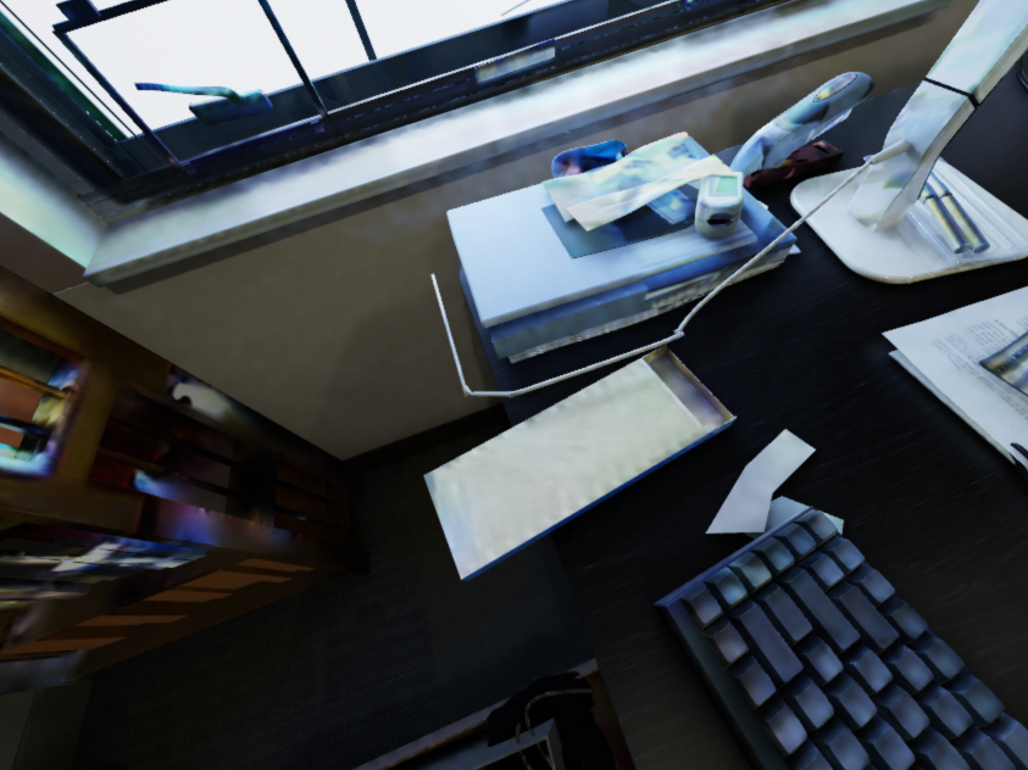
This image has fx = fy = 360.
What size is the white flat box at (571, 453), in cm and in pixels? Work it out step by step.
Real size ≈ 24.9 cm
Edge pixels: (443, 529), (698, 379)
Apparent size = √((698 - 443)² + (529 - 379)²) = 296 px
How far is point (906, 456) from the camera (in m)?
0.27
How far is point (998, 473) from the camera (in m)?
0.26
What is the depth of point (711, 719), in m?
0.21
